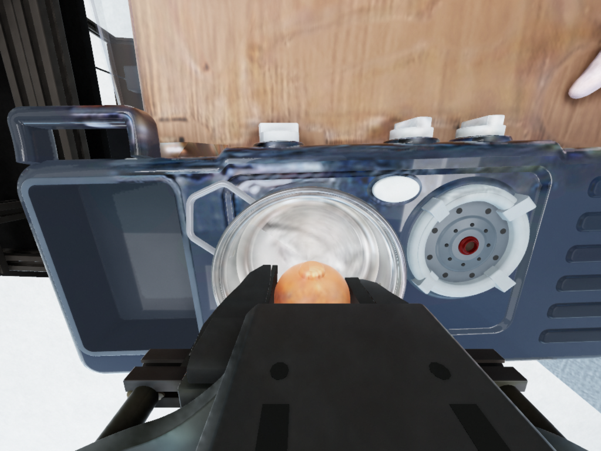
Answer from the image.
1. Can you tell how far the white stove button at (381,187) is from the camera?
About 0.140 m from the camera.
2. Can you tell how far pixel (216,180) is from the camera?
About 0.138 m from the camera.
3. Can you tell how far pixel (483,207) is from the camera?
About 0.147 m from the camera.
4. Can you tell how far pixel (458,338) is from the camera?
About 0.175 m from the camera.
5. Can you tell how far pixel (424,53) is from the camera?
About 0.158 m from the camera.
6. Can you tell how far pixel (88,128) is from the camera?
About 0.142 m from the camera.
